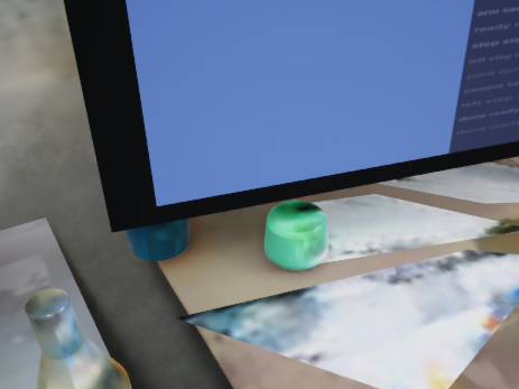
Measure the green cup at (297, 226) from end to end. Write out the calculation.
Real size: about 7.9 cm
Edge pixels: (297, 200), (297, 270)
Size in pixels = 270 - 200 = 70 px
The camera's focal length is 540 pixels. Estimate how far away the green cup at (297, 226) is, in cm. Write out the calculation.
Depth = focal length * real size / size in pixels = 540 * 7.9 / 70 = 60.9 cm
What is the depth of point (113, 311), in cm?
98.0
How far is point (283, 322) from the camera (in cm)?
53.4
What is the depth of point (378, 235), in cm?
64.7
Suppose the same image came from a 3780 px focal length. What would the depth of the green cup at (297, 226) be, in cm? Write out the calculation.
Depth = focal length * real size / size in pixels = 3780 * 7.9 / 70 = 426.6 cm
